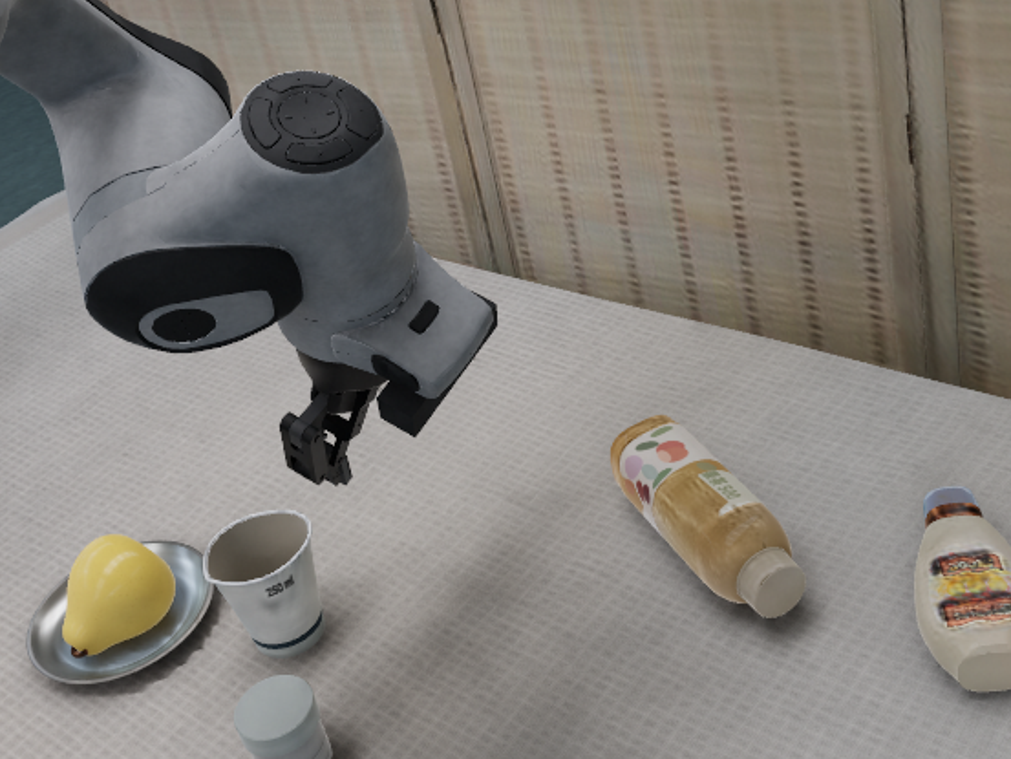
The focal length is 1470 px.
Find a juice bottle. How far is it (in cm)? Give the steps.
Pixel: (712, 527)
Opposite edges: (663, 538), (730, 472)
Apparent size = sqrt((730 - 663)^2 + (538 - 472)^2) = 94 px
True size: about 6.6 cm
Distance from the camera = focal length * true size / apparent size = 1470 * 6.6 / 94 = 103.2 cm
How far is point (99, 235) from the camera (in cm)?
75.0
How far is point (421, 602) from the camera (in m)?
1.051
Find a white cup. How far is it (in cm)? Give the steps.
Pixel: (284, 600)
Opposite edges: (253, 514), (272, 656)
Apparent size = sqrt((272 - 253)^2 + (656 - 514)^2) = 143 px
True size: about 9.9 cm
Distance from the camera = focal length * true size / apparent size = 1470 * 9.9 / 143 = 101.8 cm
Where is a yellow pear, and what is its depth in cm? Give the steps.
Pixel: (99, 578)
Opposite edges: (65, 612), (166, 562)
Apparent size = sqrt((166 - 65)^2 + (612 - 562)^2) = 113 px
True size: about 7.7 cm
Distance from the camera = focal length * true size / apparent size = 1470 * 7.7 / 113 = 100.2 cm
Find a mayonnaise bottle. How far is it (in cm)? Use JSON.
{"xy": [979, 591], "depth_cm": 90.2}
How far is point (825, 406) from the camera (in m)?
1.143
